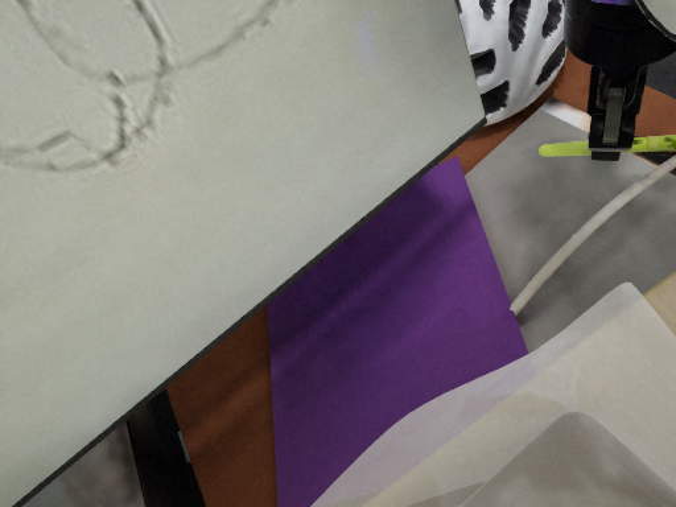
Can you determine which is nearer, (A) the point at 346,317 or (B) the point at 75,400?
(B) the point at 75,400

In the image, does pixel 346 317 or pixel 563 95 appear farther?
pixel 563 95

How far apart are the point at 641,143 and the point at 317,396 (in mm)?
348

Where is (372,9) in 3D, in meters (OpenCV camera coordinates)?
(0.021, -0.145, 0.313)

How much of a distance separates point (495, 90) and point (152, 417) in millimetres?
1110

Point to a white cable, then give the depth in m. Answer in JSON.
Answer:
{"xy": [666, 168], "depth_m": 0.410}

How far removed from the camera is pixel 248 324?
569 millimetres

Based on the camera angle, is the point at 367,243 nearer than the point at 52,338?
No

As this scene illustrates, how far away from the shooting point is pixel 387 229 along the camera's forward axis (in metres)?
0.53

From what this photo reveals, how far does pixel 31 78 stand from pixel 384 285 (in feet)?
1.09

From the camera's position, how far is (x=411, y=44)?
1.122 ft

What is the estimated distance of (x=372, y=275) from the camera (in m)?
0.51

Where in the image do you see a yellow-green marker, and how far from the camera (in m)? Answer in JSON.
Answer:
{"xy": [553, 148], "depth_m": 0.466}

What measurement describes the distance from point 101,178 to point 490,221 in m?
0.35

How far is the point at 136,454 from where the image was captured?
1.13 metres

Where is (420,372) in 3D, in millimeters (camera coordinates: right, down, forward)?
(69, 99, 438)

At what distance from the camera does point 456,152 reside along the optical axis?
56.8 cm

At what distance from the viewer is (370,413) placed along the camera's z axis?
0.44 metres

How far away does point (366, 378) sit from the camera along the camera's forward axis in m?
0.46
